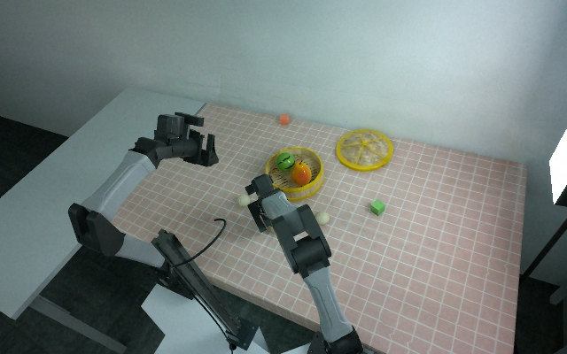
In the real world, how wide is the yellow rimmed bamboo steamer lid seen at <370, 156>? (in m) 0.22 m
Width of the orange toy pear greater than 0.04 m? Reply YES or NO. YES
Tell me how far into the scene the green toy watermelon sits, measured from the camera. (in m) 1.31 m
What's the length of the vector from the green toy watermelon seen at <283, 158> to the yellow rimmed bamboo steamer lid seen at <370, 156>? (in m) 0.34 m
